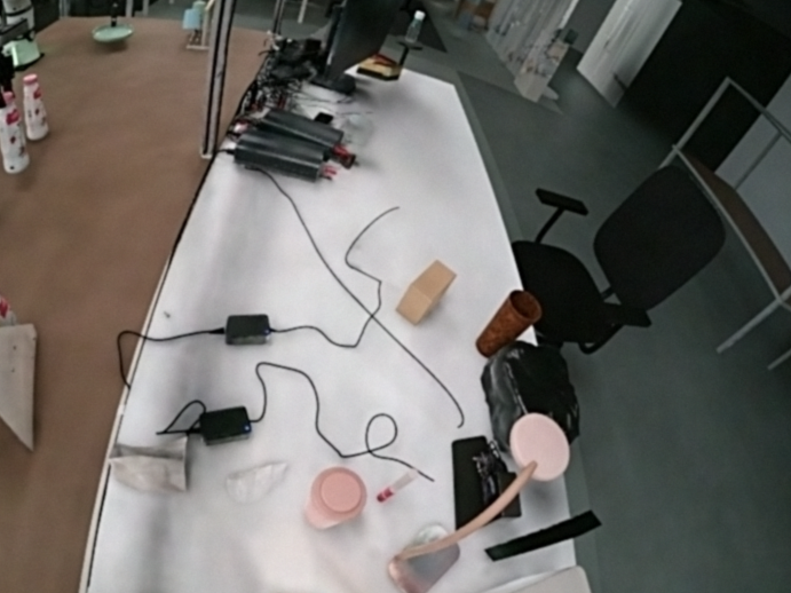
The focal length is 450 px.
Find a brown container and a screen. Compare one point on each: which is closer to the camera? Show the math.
Brown container: at (523, 315), depth ≈ 95.7 cm
Screen: at (371, 26), depth ≈ 144.3 cm
Depths: 95.7 < 144.3
Answer: brown container
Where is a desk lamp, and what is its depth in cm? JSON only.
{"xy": [538, 443], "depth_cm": 51.0}
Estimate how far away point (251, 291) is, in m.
0.928
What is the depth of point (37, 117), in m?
0.941
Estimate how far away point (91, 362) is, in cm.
72.3
